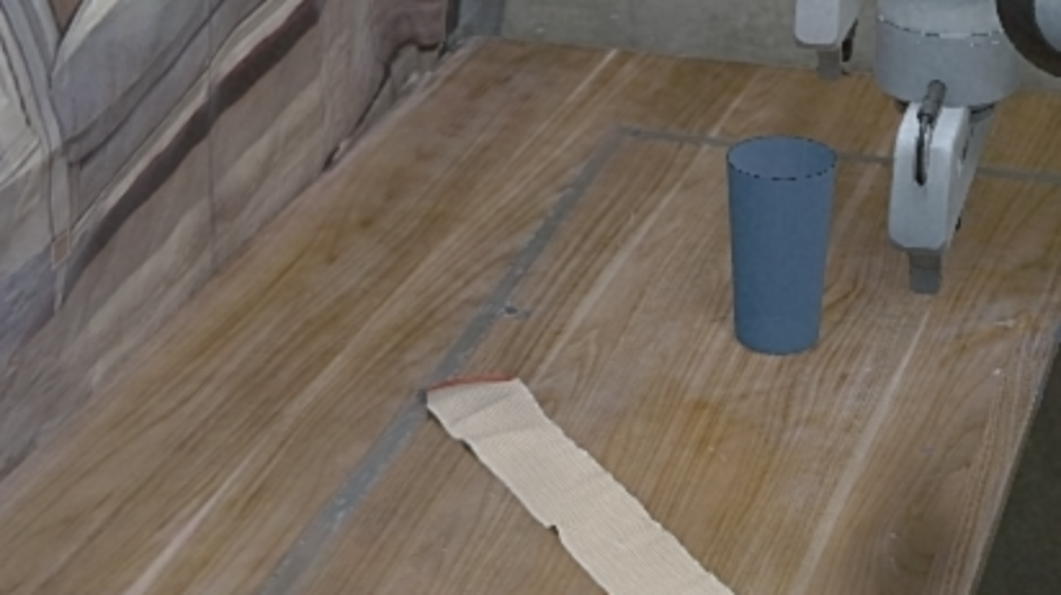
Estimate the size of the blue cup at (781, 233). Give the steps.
Physical size ≈ 18.4 cm
Edges: (781, 136), (781, 355)
Apparent size = 355 - 136 = 219 px
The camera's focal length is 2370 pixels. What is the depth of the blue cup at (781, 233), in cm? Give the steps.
Depth = focal length · physical size / apparent size = 2370 · 18.4 / 219 = 199.1 cm
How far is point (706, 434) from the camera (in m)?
1.884
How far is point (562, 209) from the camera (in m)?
2.281
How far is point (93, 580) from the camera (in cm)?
173.0
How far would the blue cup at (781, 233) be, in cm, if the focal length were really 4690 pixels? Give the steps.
Depth = focal length · physical size / apparent size = 4690 · 18.4 / 219 = 394.0 cm
